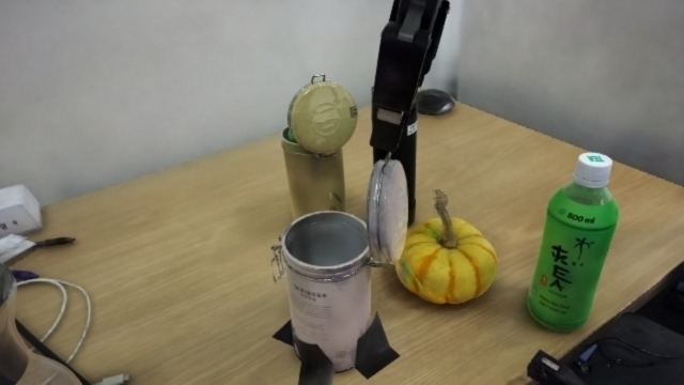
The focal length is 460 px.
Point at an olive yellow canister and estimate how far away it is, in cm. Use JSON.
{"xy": [323, 128], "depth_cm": 59.3}
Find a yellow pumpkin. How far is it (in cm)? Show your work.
Position in the image: (459, 247)
Opposite edges: (409, 230), (491, 282)
Size in pixels = sqrt((491 - 409)**2 + (282 - 230)**2) = 97 px
Physical size ~ 12.2 cm
Distance = focal length * physical size / size in pixels = 460 * 12.2 / 97 = 57.9 cm
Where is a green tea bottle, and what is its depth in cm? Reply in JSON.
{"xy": [575, 261], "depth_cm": 46.9}
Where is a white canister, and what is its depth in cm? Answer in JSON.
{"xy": [325, 244], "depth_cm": 51.1}
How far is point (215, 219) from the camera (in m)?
0.768
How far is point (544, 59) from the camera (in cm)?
94.0
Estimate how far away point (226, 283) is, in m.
0.633
